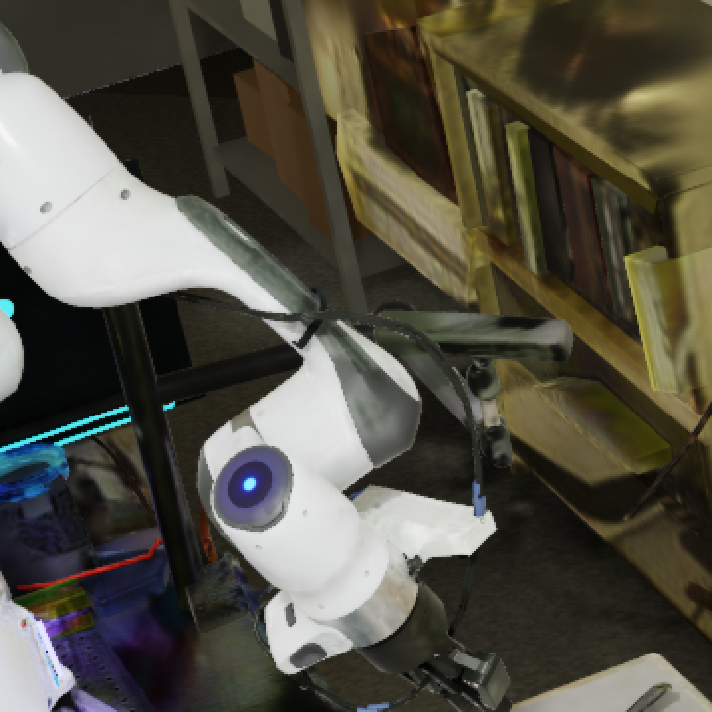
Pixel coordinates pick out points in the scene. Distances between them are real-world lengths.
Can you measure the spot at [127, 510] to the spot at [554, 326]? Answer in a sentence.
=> They're about 2.4 ft apart.
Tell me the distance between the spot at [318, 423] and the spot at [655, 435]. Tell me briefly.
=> Estimated: 6.2 ft.
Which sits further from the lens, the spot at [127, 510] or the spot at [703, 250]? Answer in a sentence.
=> The spot at [703, 250] sits farther back.
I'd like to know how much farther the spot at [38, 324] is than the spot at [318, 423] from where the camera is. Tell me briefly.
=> 2.6 ft.
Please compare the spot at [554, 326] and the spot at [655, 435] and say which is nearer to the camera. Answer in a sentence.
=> The spot at [554, 326] is closer to the camera.
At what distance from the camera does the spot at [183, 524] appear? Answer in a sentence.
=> The depth is 9.7 ft.
